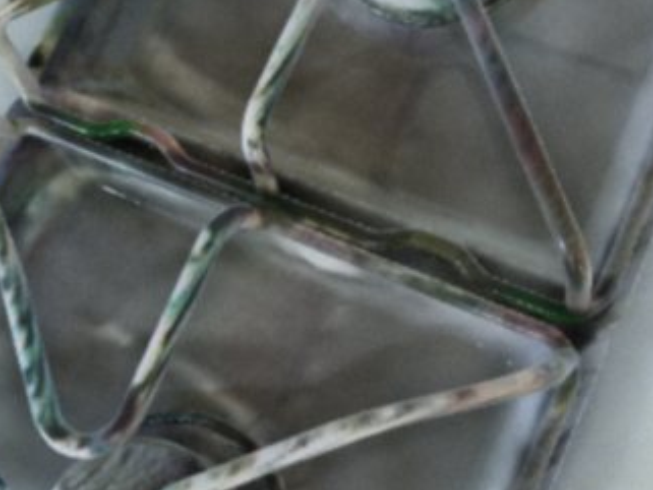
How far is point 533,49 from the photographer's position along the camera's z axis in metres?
0.263

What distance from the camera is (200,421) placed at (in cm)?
26.1

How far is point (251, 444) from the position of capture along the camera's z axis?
25.4 cm

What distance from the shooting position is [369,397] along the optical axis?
0.829ft

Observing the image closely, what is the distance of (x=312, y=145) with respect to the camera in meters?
0.281

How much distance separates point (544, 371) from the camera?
185 mm

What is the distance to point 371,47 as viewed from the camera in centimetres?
28.3

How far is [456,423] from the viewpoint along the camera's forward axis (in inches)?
9.50
